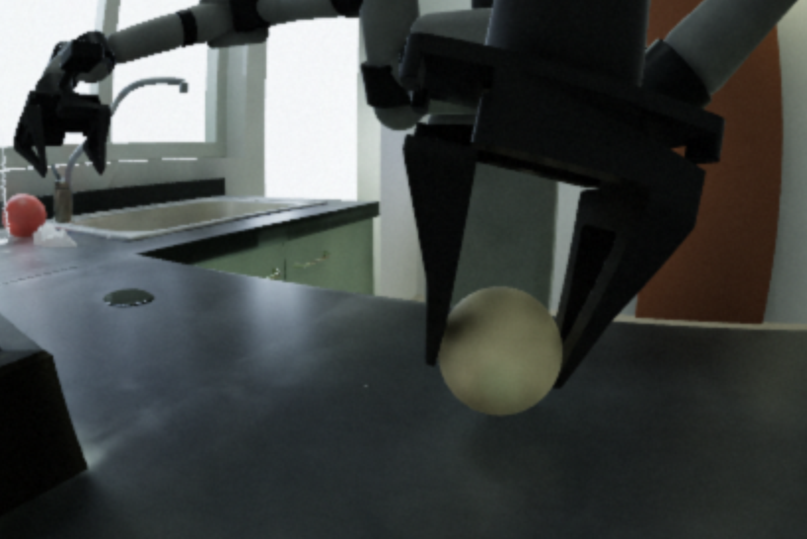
<question>open gripper how much for the pale egg?</question>
<answer>40 millimetres</answer>
<question>How far is the pale egg from where the picture was taken?</question>
<answer>127 millimetres</answer>
